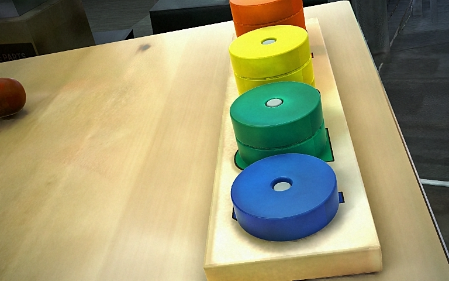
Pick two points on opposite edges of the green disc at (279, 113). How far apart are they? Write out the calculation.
Actual size: about 3.6 cm
Edge pixels: (232, 123), (321, 105)
Size in pixels = sqrt((321 - 232)^2 + (123 - 105)^2) = 91 px
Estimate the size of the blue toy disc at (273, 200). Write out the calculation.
Actual size: about 3.6 cm
Edge pixels: (234, 210), (337, 184)
Size in pixels = sqrt((337 - 234)^2 + (210 - 184)^2) = 106 px
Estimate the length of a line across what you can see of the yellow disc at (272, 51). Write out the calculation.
Actual size: about 3.6 cm
Edge pixels: (231, 59), (309, 44)
Size in pixels = sqrt((309 - 231)^2 + (59 - 44)^2) = 79 px
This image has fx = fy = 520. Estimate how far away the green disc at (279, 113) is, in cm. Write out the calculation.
Depth = focal length * actual size / size in pixels = 520 * 3.6 / 91 = 20.6 cm
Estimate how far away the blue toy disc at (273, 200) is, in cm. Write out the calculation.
Depth = focal length * actual size / size in pixels = 520 * 3.6 / 106 = 17.7 cm
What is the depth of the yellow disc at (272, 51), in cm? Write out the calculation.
Depth = focal length * actual size / size in pixels = 520 * 3.6 / 79 = 23.7 cm
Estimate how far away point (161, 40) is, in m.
0.405
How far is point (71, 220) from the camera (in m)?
0.228
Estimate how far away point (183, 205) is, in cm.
22.0
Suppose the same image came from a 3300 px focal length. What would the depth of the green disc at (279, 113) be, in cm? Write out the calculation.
Depth = focal length * actual size / size in pixels = 3300 * 3.6 / 91 = 130.5 cm
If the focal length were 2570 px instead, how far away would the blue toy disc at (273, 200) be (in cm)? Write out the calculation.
Depth = focal length * actual size / size in pixels = 2570 * 3.6 / 106 = 87.3 cm
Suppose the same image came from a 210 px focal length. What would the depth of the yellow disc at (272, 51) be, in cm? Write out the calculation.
Depth = focal length * actual size / size in pixels = 210 * 3.6 / 79 = 9.6 cm
